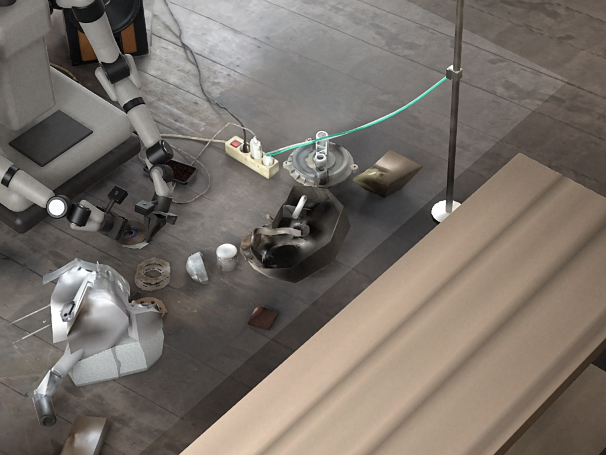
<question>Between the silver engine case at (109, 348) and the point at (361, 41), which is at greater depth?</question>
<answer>point at (361, 41)</answer>
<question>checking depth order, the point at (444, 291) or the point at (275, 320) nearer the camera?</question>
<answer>point at (444, 291)</answer>
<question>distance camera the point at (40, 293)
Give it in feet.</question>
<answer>14.7</answer>
